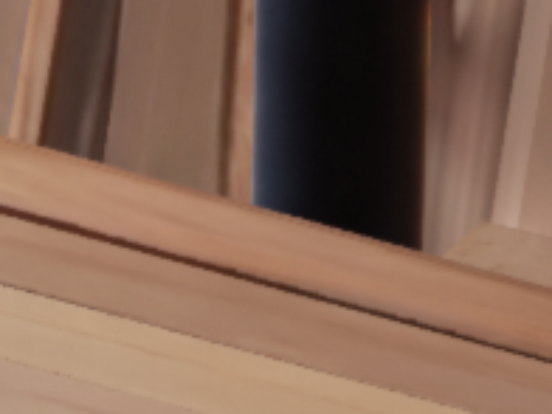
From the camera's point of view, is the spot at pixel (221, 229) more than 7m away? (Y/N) N
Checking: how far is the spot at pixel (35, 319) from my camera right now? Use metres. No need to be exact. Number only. 4.1
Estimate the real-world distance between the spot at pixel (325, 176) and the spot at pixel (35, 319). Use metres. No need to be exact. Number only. 0.8
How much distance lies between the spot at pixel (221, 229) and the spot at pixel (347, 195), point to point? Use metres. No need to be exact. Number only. 0.6
